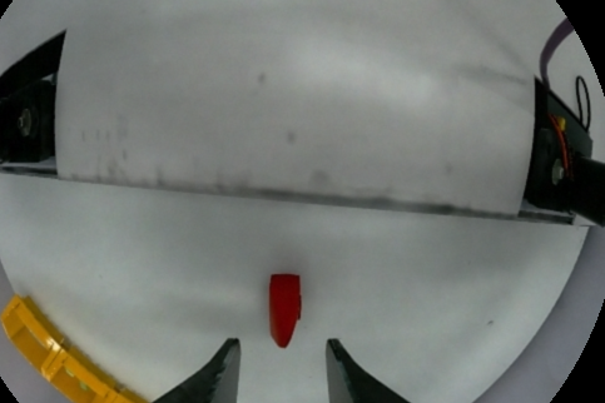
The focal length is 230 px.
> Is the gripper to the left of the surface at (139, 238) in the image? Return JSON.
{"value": false}
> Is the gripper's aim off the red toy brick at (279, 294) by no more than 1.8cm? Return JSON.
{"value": false}
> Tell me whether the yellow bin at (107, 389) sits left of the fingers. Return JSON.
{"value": true}
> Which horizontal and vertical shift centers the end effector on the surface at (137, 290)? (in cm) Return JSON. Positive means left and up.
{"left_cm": 13.0, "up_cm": 1.2}
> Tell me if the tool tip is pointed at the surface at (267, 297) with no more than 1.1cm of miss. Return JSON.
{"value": false}
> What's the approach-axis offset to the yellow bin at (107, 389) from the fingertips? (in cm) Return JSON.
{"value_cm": 10.7}
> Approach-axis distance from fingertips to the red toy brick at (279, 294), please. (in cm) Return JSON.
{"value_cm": 2.3}
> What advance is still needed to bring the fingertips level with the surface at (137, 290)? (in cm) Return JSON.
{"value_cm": 5.4}
